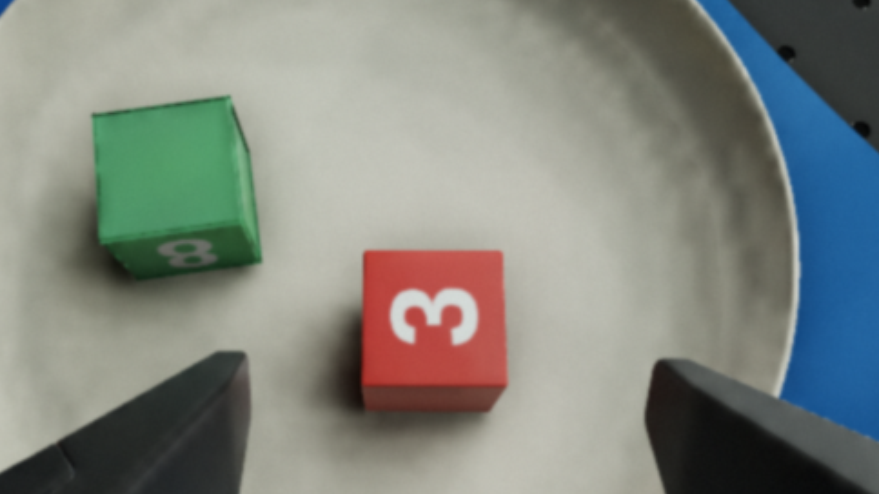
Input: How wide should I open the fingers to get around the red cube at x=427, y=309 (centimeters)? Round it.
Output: About 3 cm.
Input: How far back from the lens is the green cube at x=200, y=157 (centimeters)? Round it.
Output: About 18 cm.
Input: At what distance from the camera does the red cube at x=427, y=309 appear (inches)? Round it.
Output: About 6 in.
